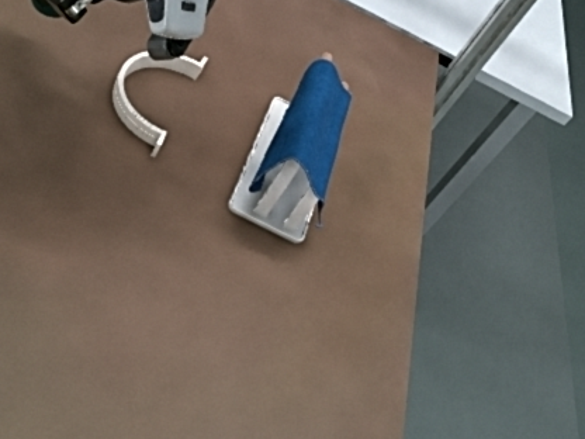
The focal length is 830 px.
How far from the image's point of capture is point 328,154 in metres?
1.03

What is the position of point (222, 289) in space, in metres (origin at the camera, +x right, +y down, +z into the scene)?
(-0.079, 0.079, 0.968)

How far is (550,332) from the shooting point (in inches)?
88.73

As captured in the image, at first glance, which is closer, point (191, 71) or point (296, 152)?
point (296, 152)

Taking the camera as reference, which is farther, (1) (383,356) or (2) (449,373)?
(2) (449,373)

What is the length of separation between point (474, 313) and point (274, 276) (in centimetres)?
127.7

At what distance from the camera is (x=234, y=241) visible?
101.6cm

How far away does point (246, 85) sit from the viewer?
1.20 metres

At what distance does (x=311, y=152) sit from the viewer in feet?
3.18

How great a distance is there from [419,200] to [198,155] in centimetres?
33.9

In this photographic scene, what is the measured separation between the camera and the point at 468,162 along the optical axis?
5.599ft

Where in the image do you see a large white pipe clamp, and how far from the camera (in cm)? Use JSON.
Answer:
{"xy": [141, 131], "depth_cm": 104.1}

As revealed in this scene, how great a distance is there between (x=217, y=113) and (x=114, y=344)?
1.272 feet

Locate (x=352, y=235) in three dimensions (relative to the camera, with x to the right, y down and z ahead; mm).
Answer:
(80, 21, 1107)

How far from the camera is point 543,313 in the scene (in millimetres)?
2289

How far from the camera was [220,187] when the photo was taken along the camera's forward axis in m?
1.06

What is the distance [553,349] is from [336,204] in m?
1.31

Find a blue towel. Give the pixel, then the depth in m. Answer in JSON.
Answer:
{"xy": [301, 135], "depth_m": 0.975}

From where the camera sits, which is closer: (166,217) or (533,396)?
(166,217)
